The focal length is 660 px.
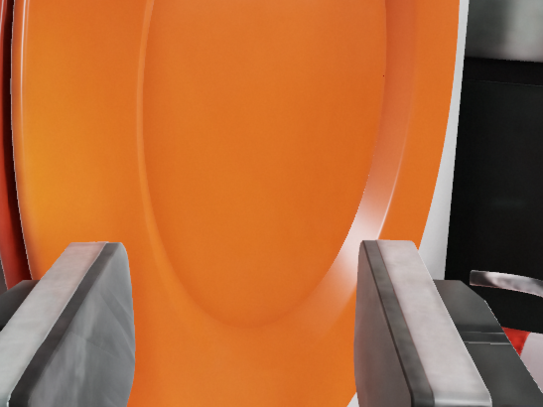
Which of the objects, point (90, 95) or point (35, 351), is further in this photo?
point (90, 95)

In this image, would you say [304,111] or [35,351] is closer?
[35,351]

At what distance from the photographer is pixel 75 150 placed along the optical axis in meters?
0.125

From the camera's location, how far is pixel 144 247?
0.503 ft

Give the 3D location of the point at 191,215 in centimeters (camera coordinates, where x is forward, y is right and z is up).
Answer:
(18.4, -2.2, -0.3)

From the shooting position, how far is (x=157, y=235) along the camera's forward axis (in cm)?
16.9

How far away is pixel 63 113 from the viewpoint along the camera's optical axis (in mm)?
120

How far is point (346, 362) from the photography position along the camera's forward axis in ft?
0.898

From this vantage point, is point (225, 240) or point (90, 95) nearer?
point (90, 95)

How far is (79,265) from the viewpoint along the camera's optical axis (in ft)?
0.251

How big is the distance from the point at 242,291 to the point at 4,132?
11.5 cm

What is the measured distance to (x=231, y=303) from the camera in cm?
21.1

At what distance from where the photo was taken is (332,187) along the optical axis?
0.866ft

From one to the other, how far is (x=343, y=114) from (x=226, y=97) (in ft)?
0.273

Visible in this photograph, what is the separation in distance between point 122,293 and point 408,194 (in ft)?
0.801

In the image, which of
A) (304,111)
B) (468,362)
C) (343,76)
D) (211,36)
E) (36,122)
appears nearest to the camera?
(468,362)

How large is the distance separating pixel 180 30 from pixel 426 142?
7.09 inches

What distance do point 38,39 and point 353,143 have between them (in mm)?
180

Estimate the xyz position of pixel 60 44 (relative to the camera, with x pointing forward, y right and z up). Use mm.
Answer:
(116, -36, 27)

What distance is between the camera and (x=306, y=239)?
251 mm

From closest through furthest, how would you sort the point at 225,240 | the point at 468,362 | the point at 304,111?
1. the point at 468,362
2. the point at 225,240
3. the point at 304,111

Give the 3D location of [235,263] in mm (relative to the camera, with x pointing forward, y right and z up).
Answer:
(209, -11, -19)
